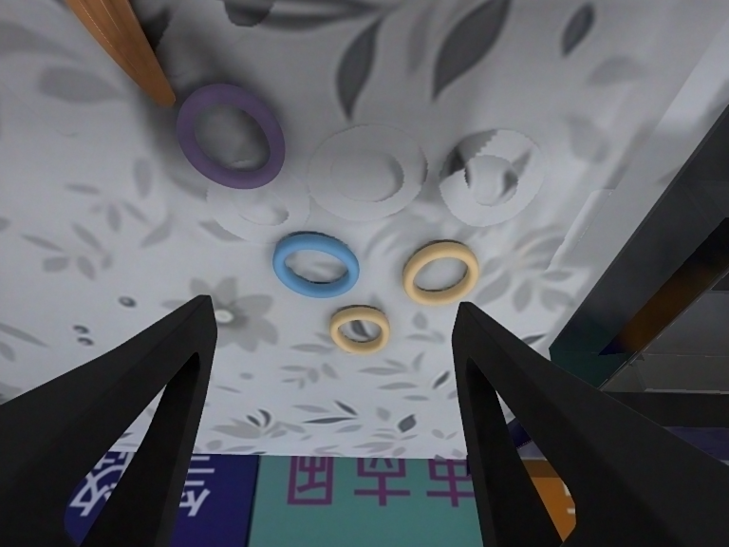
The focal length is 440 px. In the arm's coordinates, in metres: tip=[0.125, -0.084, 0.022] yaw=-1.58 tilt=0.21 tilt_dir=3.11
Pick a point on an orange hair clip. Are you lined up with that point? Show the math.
Orange hair clip: at (121, 23)
Where the gripper would land: (343, 154)
Error right in the picture ~ -0.066 m
Error up in the picture ~ 0.043 m
Picture right, in the arm's axes = (cos(yaw), sin(yaw)) = (cos(-1.58), sin(-1.58)) = (-0.009, -1.000)
Picture up, in the arm's axes = (-sin(yaw), cos(yaw)) = (1.000, -0.009)
Move = error right * picture right + error up * picture up = -0.066 * (-0.009, -1.000) + 0.043 * (1.000, -0.009) = (0.044, 0.066) m
Target = tip + move = (0.125, -0.084) + (0.044, 0.066) = (0.169, -0.018) m
Distance to move = sqrt(0.044**2 + 0.066**2) = 0.079 m
Lined up (within 0.02 m)? 0.079 >= 0.02, so no
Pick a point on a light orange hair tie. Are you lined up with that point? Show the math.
Light orange hair tie: at (436, 254)
Where the gripper would land: (343, 154)
Error right in the picture ~ 0.043 m
Error up in the picture ~ -0.044 m
Picture right, in the arm's axes = (cos(yaw), sin(yaw)) = (cos(-1.58), sin(-1.58)) = (-0.009, -1.000)
Picture up, in the arm's axes = (-sin(yaw), cos(yaw)) = (1.000, -0.009)
Move = error right * picture right + error up * picture up = 0.043 * (-0.009, -1.000) + (-0.044) * (1.000, -0.009) = (-0.044, -0.043) m
Target = tip + move = (0.125, -0.084) + (-0.044, -0.043) = (0.081, -0.127) m
Distance to move = sqrt((-0.044)**2 + (-0.043)**2) = 0.062 m
Lined up (within 0.02 m)? 0.062 >= 0.02, so no
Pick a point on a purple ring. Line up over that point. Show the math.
Purple ring: at (249, 181)
Where the gripper would land: (343, 154)
Error right in the picture ~ -0.036 m
Error up in the picture ~ -0.008 m
Picture right, in the arm's axes = (cos(yaw), sin(yaw)) = (cos(-1.58), sin(-1.58)) = (-0.009, -1.000)
Picture up, in the arm's axes = (-sin(yaw), cos(yaw)) = (1.000, -0.009)
Move = error right * picture right + error up * picture up = -0.036 * (-0.009, -1.000) + (-0.008) * (1.000, -0.009) = (-0.008, 0.036) m
Target = tip + move = (0.125, -0.084) + (-0.008, 0.036) = (0.117, -0.048) m
Distance to move = sqrt((-0.008)**2 + 0.036**2) = 0.037 m
Lined up before moving (within 0.02 m)? 0.037 >= 0.02, so no
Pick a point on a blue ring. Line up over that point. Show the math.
Blue ring: at (320, 292)
Where the gripper would land: (343, 154)
Error right in the picture ~ -0.009 m
Error up in the picture ~ -0.075 m
Picture right, in the arm's axes = (cos(yaw), sin(yaw)) = (cos(-1.58), sin(-1.58)) = (-0.009, -1.000)
Picture up, in the arm's axes = (-sin(yaw), cos(yaw)) = (1.000, -0.009)
Move = error right * picture right + error up * picture up = -0.009 * (-0.009, -1.000) + (-0.075) * (1.000, -0.009) = (-0.075, 0.010) m
Target = tip + move = (0.125, -0.084) + (-0.075, 0.010) = (0.050, -0.074) m
Distance to move = sqrt((-0.075)**2 + 0.010**2) = 0.076 m
Lined up before moving (within 0.02 m)? 0.076 >= 0.02, so no
